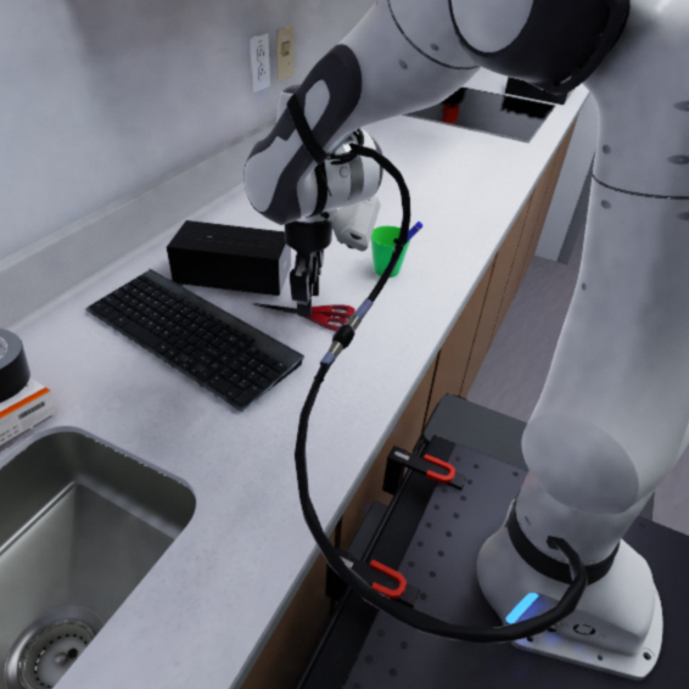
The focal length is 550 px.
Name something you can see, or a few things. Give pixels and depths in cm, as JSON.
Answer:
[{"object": "black keyboard", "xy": [233, 375], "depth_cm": 83.1}]

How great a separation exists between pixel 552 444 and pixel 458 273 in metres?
0.731

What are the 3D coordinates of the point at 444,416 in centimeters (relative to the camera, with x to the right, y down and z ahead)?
(17.2, 12.4, 94.0)

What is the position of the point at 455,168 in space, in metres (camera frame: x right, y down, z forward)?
(0.302, -0.475, 1.500)

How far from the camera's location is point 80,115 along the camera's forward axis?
0.920 metres

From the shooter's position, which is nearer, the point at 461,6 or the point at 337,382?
the point at 461,6

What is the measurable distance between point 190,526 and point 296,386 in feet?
0.864

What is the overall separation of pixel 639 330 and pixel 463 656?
442mm

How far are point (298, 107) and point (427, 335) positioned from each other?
1.578ft

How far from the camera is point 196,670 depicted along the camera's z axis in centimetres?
53.7

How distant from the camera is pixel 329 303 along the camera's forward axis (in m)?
1.005

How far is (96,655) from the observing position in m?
0.544

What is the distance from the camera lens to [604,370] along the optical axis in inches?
15.74

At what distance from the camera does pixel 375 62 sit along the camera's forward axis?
0.502m

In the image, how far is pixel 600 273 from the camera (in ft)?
1.306

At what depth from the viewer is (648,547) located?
2.420 feet

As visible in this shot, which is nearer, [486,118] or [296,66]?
[296,66]

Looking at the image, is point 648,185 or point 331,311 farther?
point 331,311
